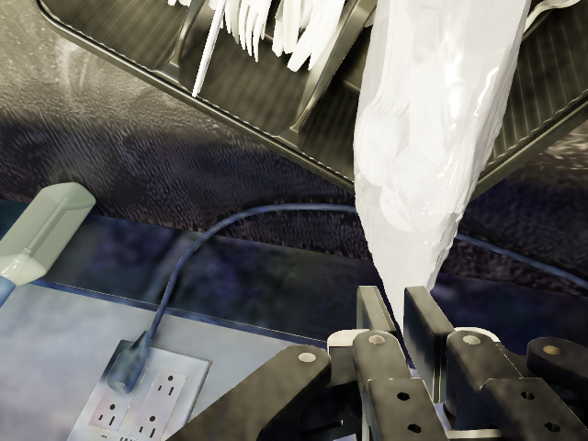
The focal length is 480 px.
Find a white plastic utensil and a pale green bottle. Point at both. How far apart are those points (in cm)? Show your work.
White plastic utensil: at (220, 5), depth ≈ 26.7 cm
Pale green bottle: at (24, 260), depth ≈ 51.6 cm
Gap in the image plane ≈ 29.8 cm
Depth gap = 51.6 - 26.7 = 24.9 cm
Total distance = √(gap in the image plane² + depth gap²) = √(29.8² + 24.9²) = 38.8 cm
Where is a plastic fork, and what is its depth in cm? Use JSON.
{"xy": [261, 9], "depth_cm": 27.9}
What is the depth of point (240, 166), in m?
0.473
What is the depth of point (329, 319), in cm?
49.5
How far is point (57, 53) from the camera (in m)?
0.424
